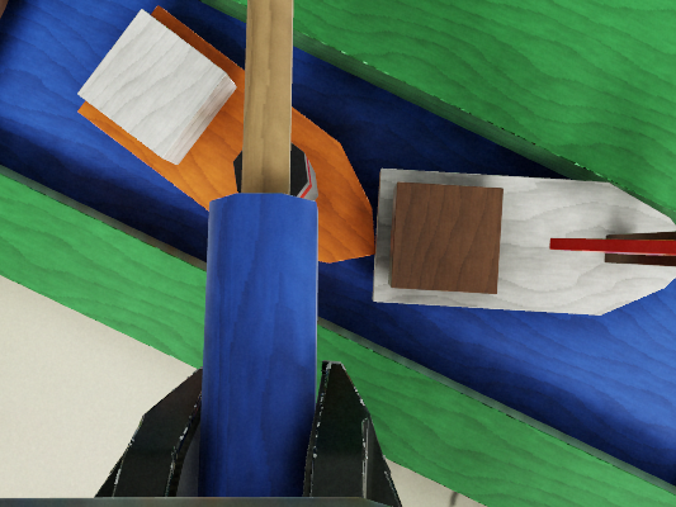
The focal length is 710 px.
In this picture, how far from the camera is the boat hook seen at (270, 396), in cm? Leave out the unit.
11.0
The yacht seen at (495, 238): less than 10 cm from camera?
No.
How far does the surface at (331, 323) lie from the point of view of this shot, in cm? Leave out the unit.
21.7
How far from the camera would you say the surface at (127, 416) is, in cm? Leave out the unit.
22.9
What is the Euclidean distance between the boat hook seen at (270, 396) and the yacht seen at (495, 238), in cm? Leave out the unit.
9.5
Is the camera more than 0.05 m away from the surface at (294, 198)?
Yes.
